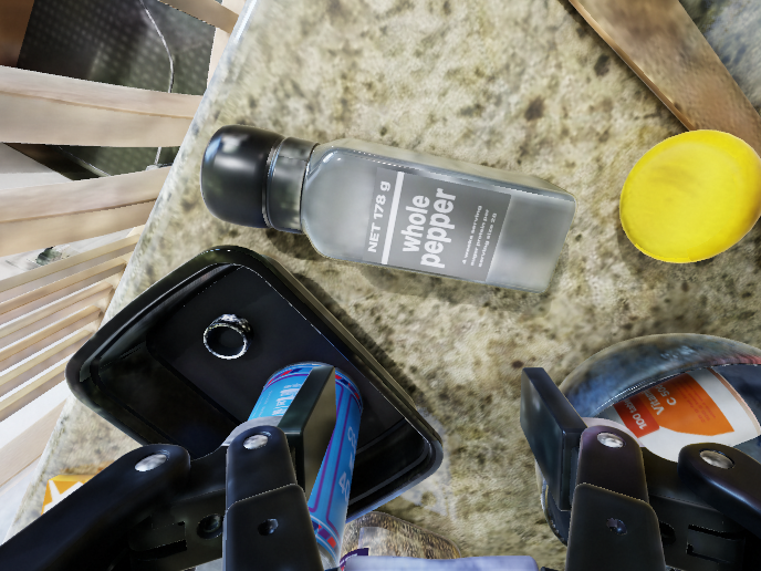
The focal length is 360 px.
<question>From the tips of the fingers, how far is it to the spice bottle at (x=404, y=196)?
A. 81 mm
B. 15 mm
C. 46 mm
D. 27 mm</question>
<answer>A. 81 mm</answer>
<question>How far laterally do the gripper fingers have to travel to be aligned with the surface at (x=437, y=286)?</question>
<answer>8 mm right.</answer>
<question>Starting from the current fingertip position, how should the arm move in the gripper frame to reach the surface at (x=334, y=4)?
A. 46 mm left, 164 mm up, 74 mm forward
B. 46 mm left, 164 mm down, 74 mm forward
C. 46 mm right, 164 mm up, 74 mm forward
D. 46 mm right, 164 mm down, 74 mm forward</question>
<answer>A. 46 mm left, 164 mm up, 74 mm forward</answer>
<question>In the wrist-mounted camera's frame, is an up or a down shift needed to point at the surface at (x=739, y=154)?
A. down
B. up</question>
<answer>B. up</answer>
<question>Looking down the gripper's axis, how far ahead of the tips is the surface at (x=437, y=286)?
A. 237 mm
B. 116 mm</question>
<answer>B. 116 mm</answer>
